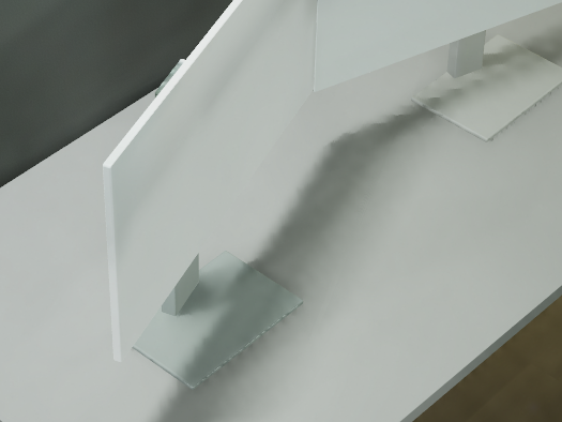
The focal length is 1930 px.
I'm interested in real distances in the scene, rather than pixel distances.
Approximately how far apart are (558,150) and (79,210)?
782 millimetres

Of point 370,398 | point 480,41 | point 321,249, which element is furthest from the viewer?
point 480,41

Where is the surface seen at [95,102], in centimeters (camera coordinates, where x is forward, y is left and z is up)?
(315.1, 30.2, 17.7)

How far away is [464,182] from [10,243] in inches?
28.56

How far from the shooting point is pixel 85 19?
3.027m

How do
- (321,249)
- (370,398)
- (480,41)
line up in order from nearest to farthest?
(370,398) → (321,249) → (480,41)

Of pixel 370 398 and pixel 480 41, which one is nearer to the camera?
pixel 370 398

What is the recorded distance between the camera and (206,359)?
2785 millimetres

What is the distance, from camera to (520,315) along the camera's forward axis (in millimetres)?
2875

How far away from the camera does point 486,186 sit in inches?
121.47

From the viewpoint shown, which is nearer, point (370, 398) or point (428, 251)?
point (370, 398)

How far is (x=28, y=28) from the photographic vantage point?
293.3 centimetres

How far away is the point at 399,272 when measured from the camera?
2937 millimetres

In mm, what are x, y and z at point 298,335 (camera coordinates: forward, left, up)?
(2835, -25, -183)

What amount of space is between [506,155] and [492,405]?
2.393ft

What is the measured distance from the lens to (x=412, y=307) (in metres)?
2.882

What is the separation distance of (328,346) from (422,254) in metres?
0.246

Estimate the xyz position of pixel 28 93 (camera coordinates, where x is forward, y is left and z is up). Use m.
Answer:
(3.008, 0.394, 0.183)

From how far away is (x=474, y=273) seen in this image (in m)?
2.939

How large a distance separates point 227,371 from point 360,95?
66.5 cm

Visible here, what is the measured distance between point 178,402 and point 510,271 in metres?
0.565

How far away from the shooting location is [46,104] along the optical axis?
3.056 meters
